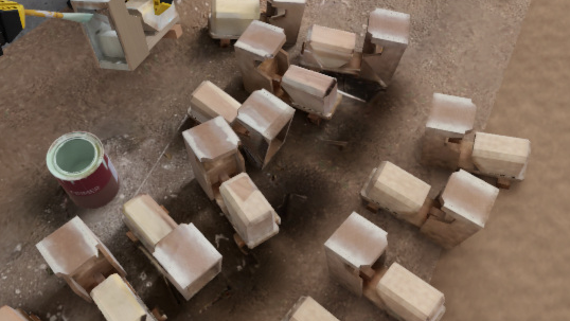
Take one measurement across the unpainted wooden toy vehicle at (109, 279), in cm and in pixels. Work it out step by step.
Physical size ≈ 9.5 cm
Edges: (85, 299), (123, 269)
Size in pixels = √((123 - 85)² + (299 - 269)²) = 48 px
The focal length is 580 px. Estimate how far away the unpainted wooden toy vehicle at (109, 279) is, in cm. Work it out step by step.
Distance from the camera = focal length × physical size / size in pixels = 580 × 9.5 / 48 = 114.8 cm
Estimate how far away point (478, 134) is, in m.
1.323
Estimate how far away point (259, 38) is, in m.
1.357
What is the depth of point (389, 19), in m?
1.393
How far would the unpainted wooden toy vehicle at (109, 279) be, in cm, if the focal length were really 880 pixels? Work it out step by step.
Distance from the camera = focal length × physical size / size in pixels = 880 × 9.5 / 48 = 174.2 cm
